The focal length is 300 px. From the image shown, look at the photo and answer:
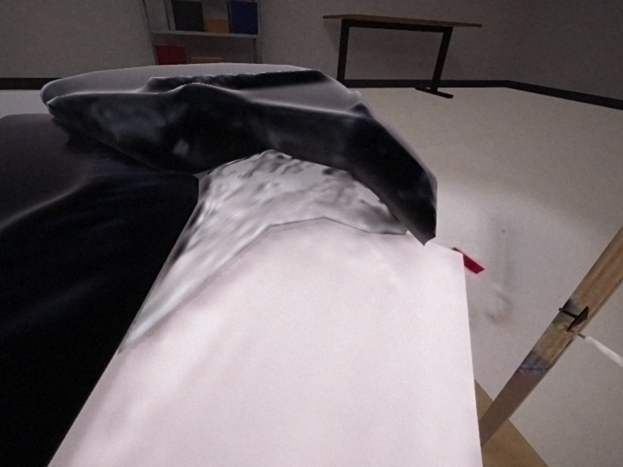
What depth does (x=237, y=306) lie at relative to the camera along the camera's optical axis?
0.067 metres

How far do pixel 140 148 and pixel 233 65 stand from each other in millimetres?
132

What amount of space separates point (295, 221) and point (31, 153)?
0.072 meters

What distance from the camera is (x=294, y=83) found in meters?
0.133

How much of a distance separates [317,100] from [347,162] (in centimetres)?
2.6

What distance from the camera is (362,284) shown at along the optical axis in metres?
0.075

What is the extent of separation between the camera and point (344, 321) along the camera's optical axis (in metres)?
0.065

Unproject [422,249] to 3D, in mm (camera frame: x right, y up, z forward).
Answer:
(32, -5, 89)

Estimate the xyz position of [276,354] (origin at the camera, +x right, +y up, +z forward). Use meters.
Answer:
(-0.007, -0.023, 0.058)

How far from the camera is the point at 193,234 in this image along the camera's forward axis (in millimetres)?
80

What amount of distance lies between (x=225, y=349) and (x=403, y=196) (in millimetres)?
50

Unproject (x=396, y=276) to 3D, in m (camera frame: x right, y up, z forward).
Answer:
(0.022, -0.011, 0.078)

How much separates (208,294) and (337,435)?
40mm

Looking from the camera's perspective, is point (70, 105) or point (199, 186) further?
point (199, 186)

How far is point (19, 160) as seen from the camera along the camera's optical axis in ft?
0.248

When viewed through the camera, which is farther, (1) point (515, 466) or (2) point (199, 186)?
(1) point (515, 466)

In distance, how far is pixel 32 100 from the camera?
22.2 centimetres

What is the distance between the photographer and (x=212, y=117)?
0.091 m

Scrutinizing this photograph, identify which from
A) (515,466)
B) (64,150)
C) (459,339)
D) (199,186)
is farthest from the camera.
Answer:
(515,466)

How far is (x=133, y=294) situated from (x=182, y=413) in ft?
0.077

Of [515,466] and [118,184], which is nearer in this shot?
[118,184]

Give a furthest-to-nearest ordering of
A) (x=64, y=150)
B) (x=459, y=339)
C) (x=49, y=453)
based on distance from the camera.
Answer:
(x=64, y=150) > (x=459, y=339) > (x=49, y=453)

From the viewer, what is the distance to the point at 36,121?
4.25 inches
